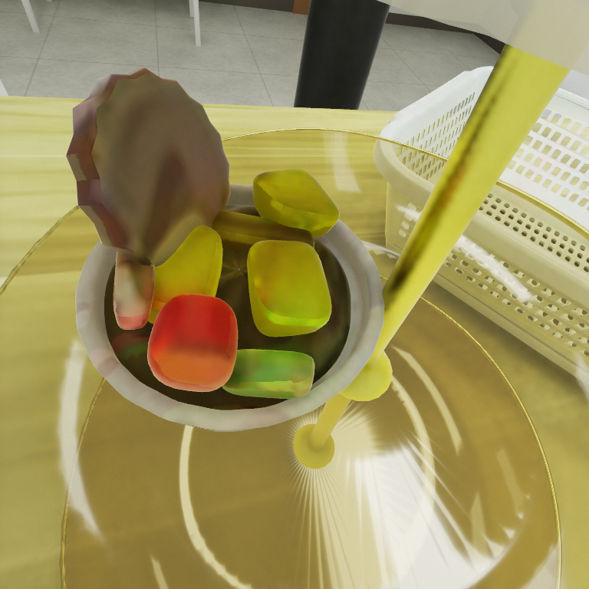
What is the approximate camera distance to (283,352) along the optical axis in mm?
63

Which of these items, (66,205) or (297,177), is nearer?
(297,177)

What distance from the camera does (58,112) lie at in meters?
0.354

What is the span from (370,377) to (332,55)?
24.57 inches

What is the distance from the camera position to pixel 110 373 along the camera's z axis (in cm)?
6.1

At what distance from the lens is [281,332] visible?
65 millimetres

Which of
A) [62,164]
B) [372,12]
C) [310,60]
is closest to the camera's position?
[62,164]

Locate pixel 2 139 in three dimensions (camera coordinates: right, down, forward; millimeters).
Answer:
(-271, -143, 316)

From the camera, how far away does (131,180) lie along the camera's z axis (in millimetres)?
56

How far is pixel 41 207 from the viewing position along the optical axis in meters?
0.277

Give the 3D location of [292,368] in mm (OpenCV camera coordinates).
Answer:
(0, 13, 61)

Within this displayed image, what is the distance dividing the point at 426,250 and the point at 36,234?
299 millimetres

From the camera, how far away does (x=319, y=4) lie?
52.9 cm

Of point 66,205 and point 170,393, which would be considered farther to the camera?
point 66,205

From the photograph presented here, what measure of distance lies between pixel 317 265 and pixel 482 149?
33mm

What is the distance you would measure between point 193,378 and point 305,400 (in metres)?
0.024

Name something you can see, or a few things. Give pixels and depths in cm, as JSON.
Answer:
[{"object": "white plastic basket", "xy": [568, 103], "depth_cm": 32.8}]

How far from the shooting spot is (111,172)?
5.3 cm
